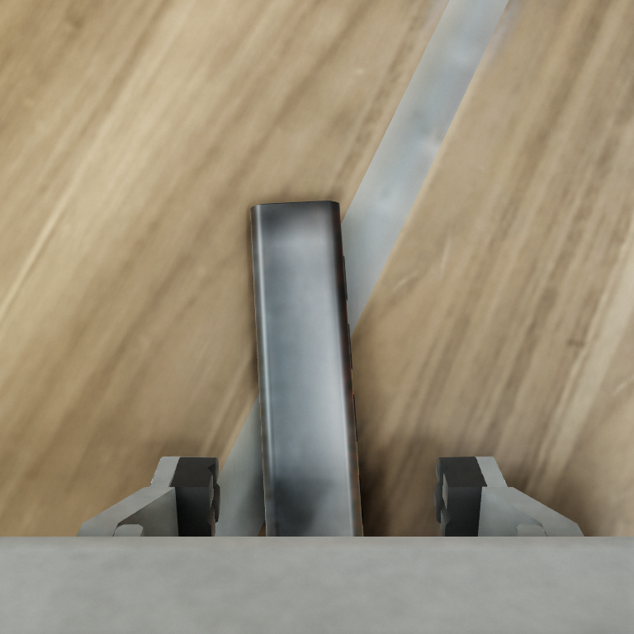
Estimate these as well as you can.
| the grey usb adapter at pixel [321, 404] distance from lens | 21.2 cm |
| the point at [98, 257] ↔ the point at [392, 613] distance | 15.0 cm |
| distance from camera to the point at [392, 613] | 12.4 cm |
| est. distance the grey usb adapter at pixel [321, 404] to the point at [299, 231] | 5.2 cm |
